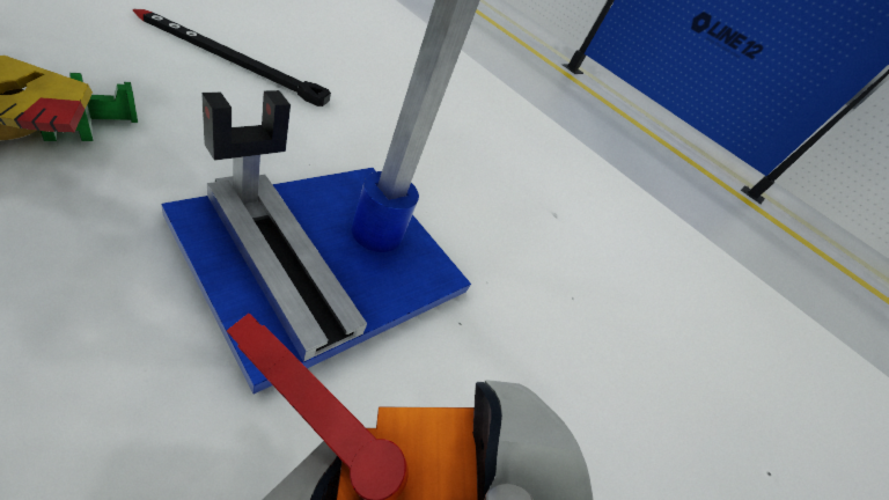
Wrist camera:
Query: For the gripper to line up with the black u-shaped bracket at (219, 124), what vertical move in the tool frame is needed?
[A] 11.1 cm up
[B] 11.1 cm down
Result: [A]
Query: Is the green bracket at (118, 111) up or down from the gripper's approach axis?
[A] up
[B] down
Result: [A]
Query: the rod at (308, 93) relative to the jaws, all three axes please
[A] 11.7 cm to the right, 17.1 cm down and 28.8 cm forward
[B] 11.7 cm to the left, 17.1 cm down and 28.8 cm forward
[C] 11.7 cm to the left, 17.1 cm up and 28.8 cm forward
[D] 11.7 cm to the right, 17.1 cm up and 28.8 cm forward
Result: [C]
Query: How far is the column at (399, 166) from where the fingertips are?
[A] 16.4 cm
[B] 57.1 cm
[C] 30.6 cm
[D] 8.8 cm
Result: [A]
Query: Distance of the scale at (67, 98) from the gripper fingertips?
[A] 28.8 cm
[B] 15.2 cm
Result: [A]
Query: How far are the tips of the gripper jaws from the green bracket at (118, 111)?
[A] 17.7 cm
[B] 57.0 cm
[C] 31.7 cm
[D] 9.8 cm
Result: [C]
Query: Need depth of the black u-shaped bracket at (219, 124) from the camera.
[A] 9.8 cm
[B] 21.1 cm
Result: [B]
